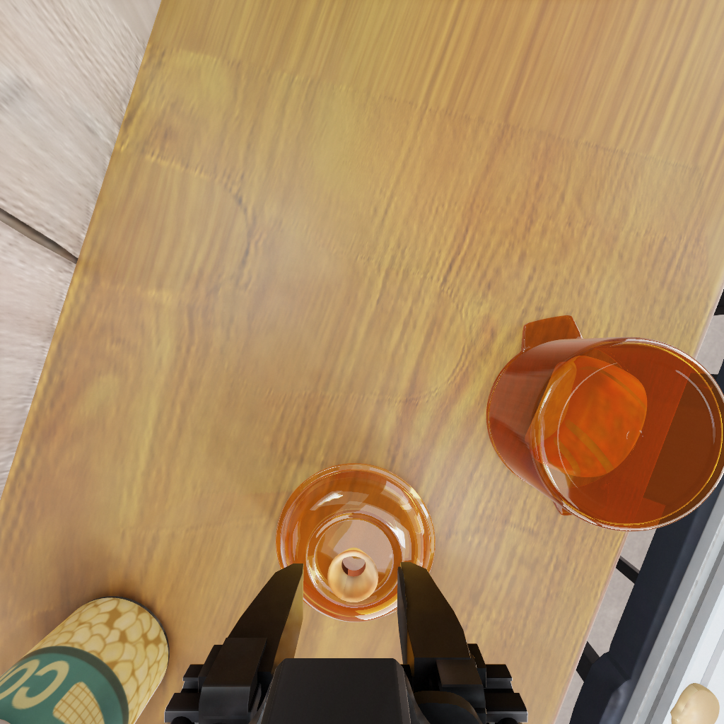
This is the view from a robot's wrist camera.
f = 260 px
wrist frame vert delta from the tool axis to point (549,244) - Up 164 millimetres
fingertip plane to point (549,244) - 26 millimetres
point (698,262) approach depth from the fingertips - 24 millimetres
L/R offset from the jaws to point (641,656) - Right 206 millimetres
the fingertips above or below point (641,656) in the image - Above
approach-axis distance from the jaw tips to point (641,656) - 64 millimetres
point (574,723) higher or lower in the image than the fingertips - Lower
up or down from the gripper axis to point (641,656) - Down
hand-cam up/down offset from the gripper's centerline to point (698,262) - Up 154 millimetres
